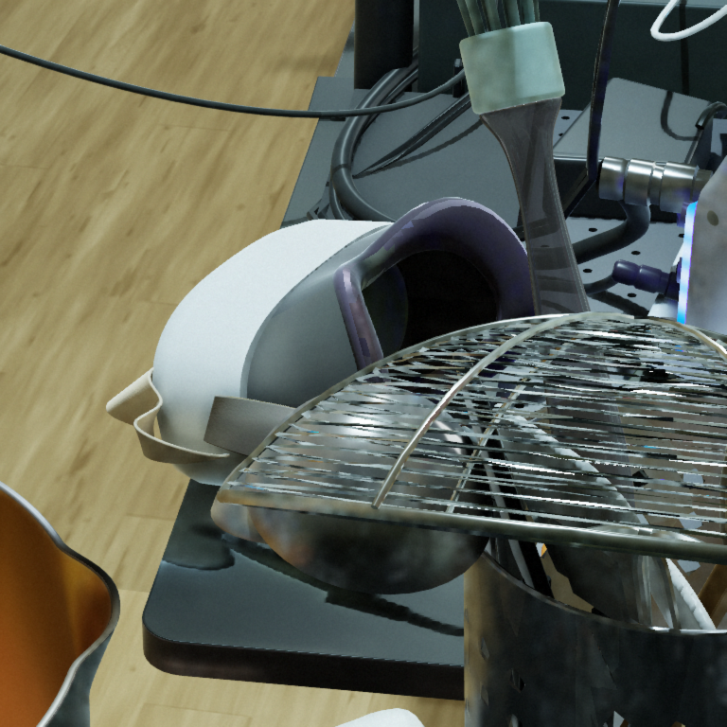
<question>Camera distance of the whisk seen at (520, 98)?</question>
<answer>26.8 in</answer>
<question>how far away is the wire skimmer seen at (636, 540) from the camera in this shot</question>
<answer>17.4 in</answer>
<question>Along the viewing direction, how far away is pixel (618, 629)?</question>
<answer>25.7 in</answer>
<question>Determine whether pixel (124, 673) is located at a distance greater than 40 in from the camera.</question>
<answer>yes</answer>
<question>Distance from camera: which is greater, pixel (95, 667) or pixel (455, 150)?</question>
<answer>pixel (455, 150)</answer>
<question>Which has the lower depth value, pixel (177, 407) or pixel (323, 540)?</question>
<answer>pixel (323, 540)</answer>
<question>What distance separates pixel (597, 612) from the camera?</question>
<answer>26.4 in</answer>
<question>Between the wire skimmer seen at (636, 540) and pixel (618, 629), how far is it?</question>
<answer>8.4 in</answer>
